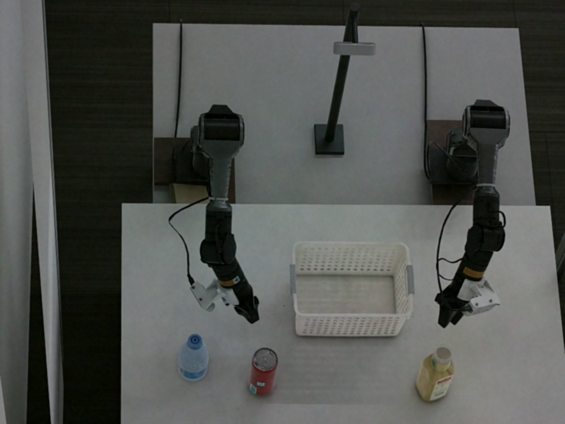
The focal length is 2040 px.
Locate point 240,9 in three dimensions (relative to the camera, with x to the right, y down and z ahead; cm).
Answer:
(-12.1, -58.2, 586.4)

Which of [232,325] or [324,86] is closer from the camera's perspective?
[232,325]

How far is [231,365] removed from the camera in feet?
14.97

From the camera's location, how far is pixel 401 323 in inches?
178.91

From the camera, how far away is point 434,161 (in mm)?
4821

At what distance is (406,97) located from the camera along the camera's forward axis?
4960 millimetres

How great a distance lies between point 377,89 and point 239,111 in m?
0.34

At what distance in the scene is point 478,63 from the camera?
5.02 m

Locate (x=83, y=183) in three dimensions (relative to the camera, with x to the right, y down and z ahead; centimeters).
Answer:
(-54.4, -7.9, 557.1)

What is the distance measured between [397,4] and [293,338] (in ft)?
5.28

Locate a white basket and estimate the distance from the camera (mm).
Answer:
(352, 301), 4653 mm

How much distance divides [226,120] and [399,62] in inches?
30.37

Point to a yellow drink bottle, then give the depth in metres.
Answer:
(433,385), 4.472 metres

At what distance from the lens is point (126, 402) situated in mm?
4503

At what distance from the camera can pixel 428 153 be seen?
4.76 meters

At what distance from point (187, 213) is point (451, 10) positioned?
150.3 centimetres

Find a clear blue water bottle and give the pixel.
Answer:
(194, 361)

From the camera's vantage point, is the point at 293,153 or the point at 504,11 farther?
the point at 504,11

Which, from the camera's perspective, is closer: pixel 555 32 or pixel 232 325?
pixel 232 325

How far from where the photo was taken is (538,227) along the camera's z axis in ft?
15.68

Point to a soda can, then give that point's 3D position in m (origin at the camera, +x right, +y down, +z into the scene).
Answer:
[261,362], at (-0.045, 0.325, 4.413)
